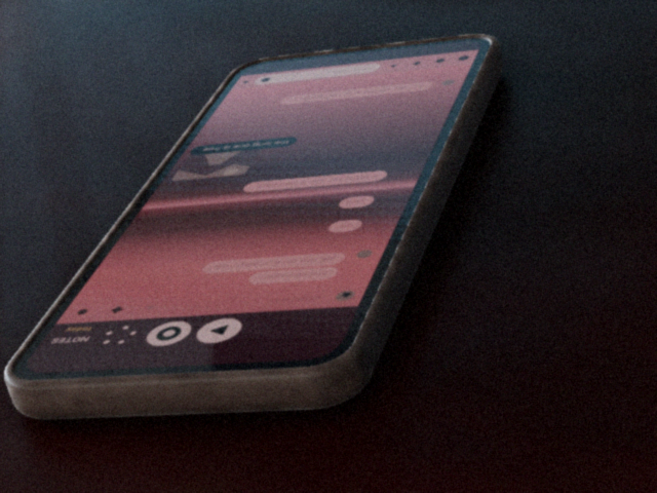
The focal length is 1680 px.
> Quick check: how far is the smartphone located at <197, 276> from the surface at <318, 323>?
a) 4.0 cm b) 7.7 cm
a
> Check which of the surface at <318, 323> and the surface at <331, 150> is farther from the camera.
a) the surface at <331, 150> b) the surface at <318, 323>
a
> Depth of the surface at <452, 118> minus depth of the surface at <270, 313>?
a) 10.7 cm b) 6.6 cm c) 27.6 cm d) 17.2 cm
b
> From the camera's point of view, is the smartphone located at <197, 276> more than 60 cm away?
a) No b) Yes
a
